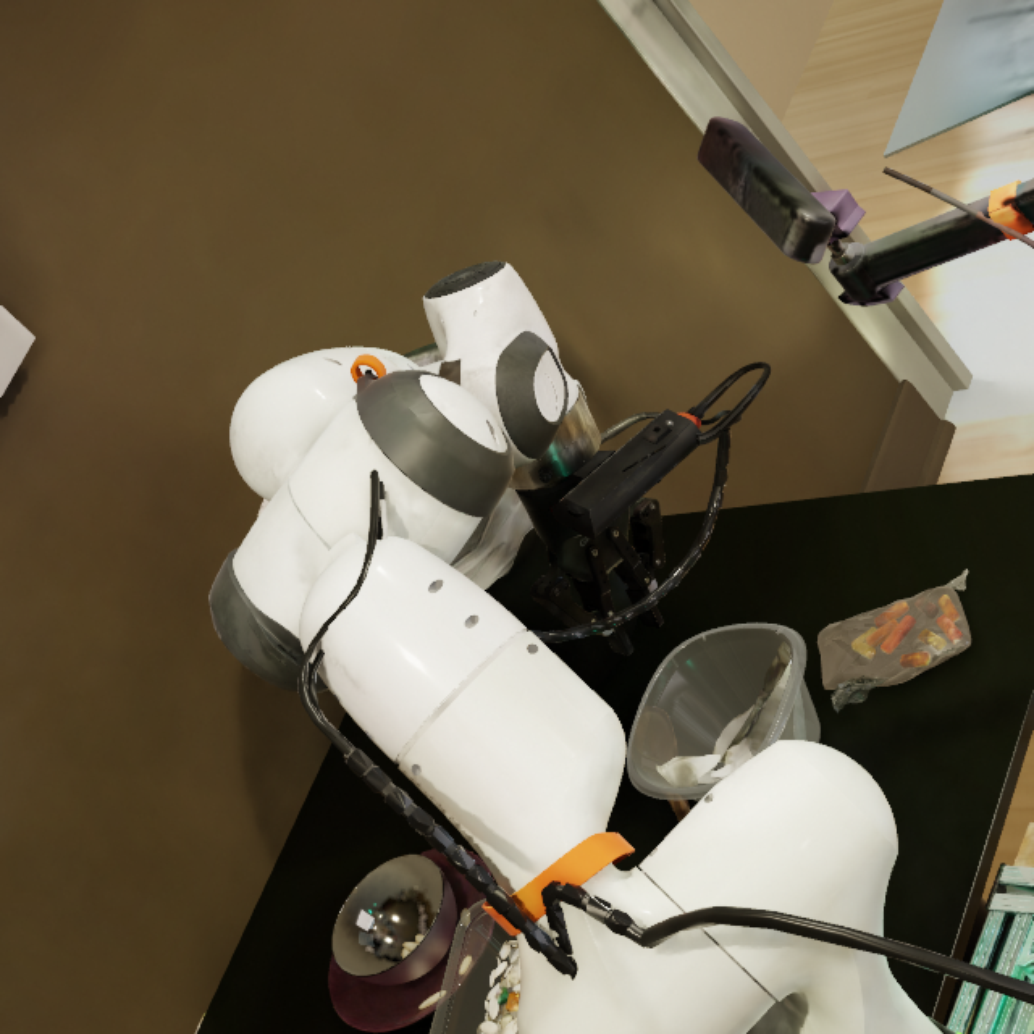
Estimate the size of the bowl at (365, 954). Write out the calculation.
True size ≈ 12.5 cm
Opposite edges: (368, 981), (429, 858)
Apparent size = √((429 - 368)² + (981 - 858)²) = 137 px
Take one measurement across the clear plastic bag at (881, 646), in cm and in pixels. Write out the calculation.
True size ≈ 13.4 cm
Opposite edges: (822, 672), (964, 612)
Apparent size = √((964 - 822)² + (672 - 612)²) = 154 px
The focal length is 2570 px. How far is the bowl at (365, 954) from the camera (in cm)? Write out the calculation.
Distance from the camera = focal length · true size / apparent size = 2570 · 12.5 / 137 = 234.5 cm
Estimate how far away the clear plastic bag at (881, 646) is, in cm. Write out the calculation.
Distance from the camera = focal length · true size / apparent size = 2570 · 13.4 / 154 = 223.6 cm
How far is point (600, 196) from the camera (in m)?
2.95
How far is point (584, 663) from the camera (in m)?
2.35
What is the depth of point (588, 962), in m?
1.41
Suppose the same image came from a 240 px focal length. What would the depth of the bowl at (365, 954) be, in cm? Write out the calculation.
Distance from the camera = focal length · true size / apparent size = 240 · 12.5 / 137 = 21.9 cm
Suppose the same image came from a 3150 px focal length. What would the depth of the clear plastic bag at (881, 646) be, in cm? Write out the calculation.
Distance from the camera = focal length · true size / apparent size = 3150 · 13.4 / 154 = 274.1 cm
